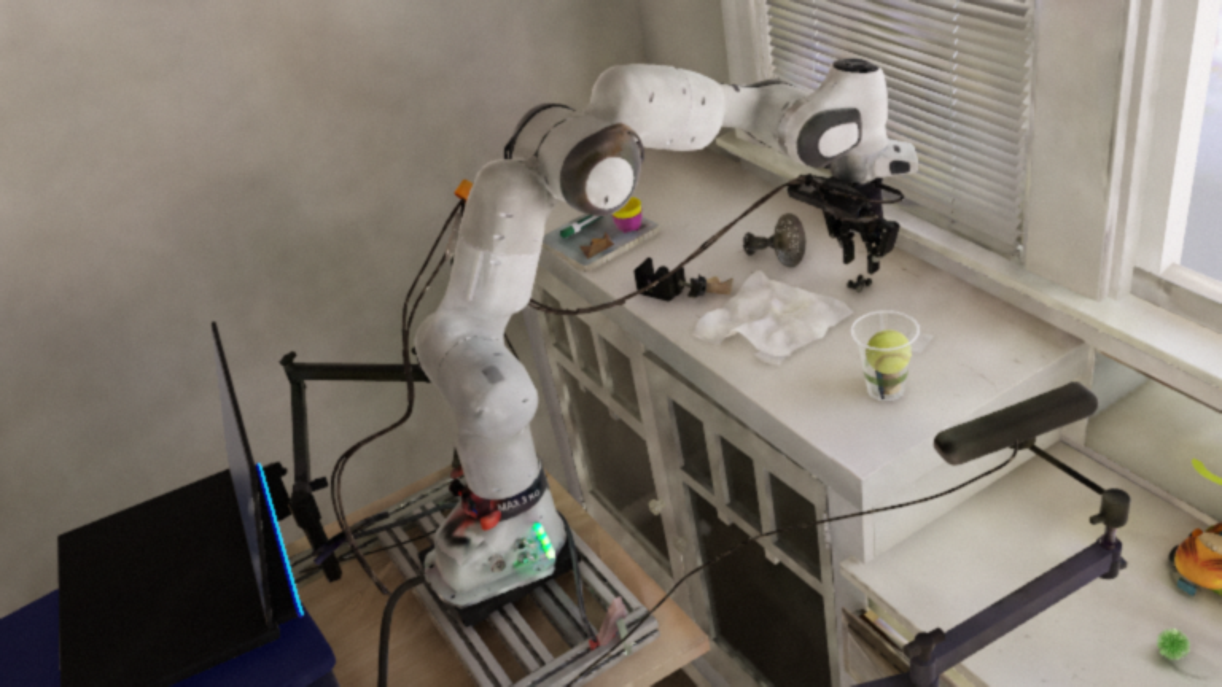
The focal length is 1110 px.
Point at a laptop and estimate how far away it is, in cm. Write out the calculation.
Position in the image: (128, 614)
Endpoints: (57, 541), (265, 482)
Span in pixels = sqrt((265 - 57)**2 + (541 - 482)**2) = 216 px
Real span ~ 30.2 cm
Depth = focal length * real span / span in pixels = 1110 * 30.2 / 216 = 155.2 cm
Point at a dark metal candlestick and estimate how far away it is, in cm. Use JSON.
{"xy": [780, 244], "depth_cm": 195.1}
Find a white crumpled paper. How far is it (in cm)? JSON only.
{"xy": [796, 314], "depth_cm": 181.9}
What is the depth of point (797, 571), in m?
1.846
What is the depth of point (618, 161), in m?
1.376
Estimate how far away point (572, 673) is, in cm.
153.2
